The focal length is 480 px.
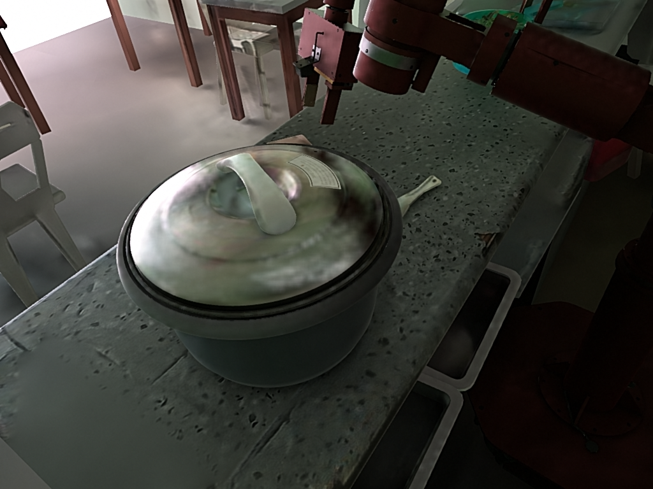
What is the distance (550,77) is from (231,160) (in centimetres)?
32.0

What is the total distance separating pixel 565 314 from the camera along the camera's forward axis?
57.68 inches

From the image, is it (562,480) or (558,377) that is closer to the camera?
(562,480)

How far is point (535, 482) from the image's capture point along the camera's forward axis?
118.5 cm

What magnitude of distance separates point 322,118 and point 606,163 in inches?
46.55

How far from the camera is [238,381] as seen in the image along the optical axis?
54.0cm

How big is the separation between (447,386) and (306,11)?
2.303 ft

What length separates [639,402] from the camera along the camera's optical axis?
123.3 cm

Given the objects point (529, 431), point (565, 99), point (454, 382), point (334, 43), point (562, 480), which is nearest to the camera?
point (565, 99)

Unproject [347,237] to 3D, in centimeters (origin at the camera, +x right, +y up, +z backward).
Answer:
(2.1, 0.7, -46.9)

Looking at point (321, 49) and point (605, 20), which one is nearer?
point (321, 49)

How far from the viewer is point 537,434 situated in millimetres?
1200

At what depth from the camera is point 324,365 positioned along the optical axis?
0.533m

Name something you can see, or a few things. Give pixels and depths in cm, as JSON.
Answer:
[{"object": "rice cooker pot", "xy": [326, 326], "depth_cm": 48.6}, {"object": "grey tray", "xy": [499, 318], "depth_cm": 99.0}, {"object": "white rice paddle", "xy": [428, 183], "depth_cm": 81.6}, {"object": "silver rice cooker lid", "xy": [195, 256], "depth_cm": 45.5}]

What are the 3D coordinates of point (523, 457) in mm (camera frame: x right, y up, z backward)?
(476, -516, -1161)

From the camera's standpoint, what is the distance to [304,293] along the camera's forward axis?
434 mm

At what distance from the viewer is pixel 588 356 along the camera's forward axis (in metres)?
1.136

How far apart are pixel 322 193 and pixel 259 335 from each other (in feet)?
0.545
